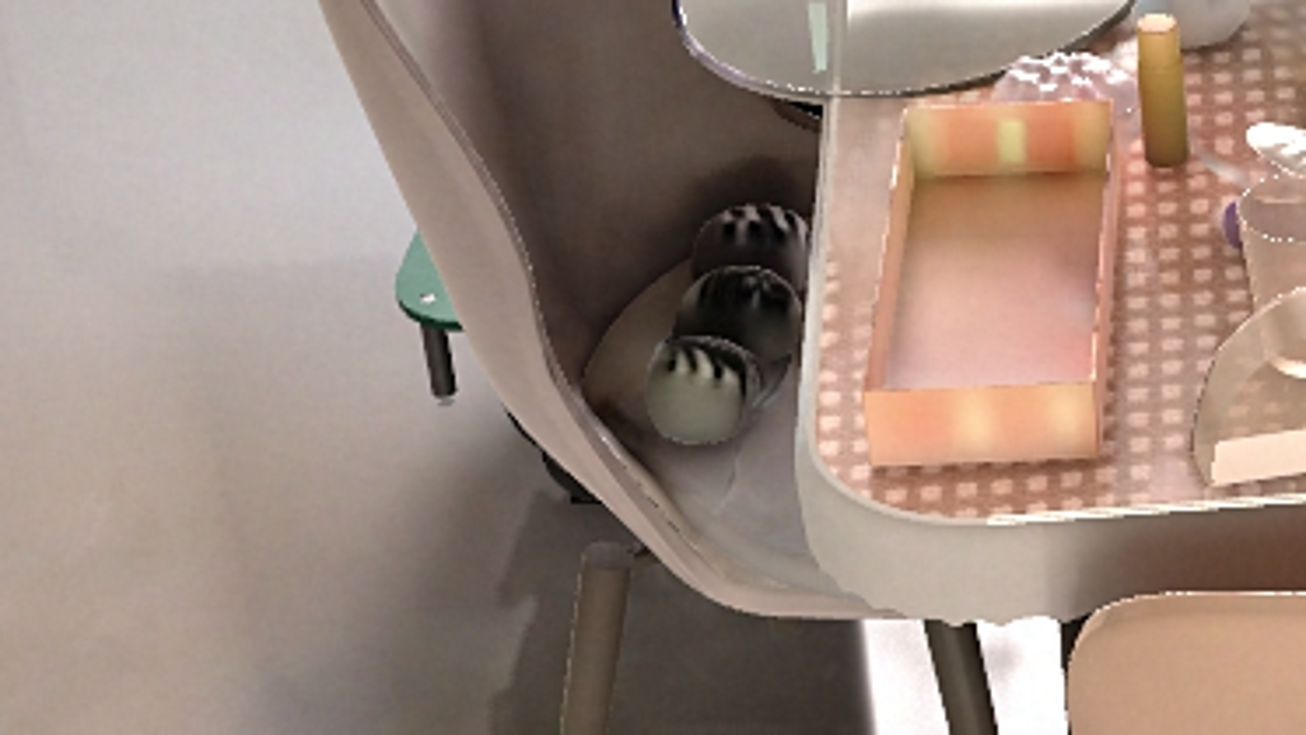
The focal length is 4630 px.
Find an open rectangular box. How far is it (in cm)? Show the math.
Pixel: (1034, 341)
Edge pixels: (878, 274), (1112, 290)
Size in the image = √((1112 − 878)² + (290 − 274)²) = 235 px
Actual size ≈ 13.7 cm
Distance = focal length × actual size ÷ size in the image = 4630 × 13.7 ÷ 235 = 269.9 cm
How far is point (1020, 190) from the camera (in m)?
2.779
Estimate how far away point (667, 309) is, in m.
3.237
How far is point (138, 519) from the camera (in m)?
3.827
